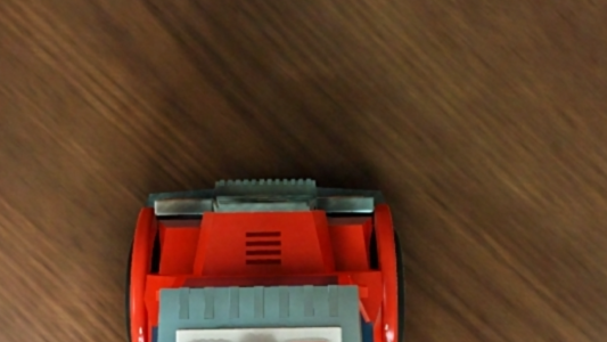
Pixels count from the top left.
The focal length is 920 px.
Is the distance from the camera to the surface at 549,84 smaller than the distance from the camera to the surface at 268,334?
nope
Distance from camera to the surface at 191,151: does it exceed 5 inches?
yep
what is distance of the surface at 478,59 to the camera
approximately 9.3 inches
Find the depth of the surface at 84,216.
approximately 9.2 inches
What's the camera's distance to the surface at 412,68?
approximately 9.3 inches
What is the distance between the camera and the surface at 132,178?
approximately 9.2 inches
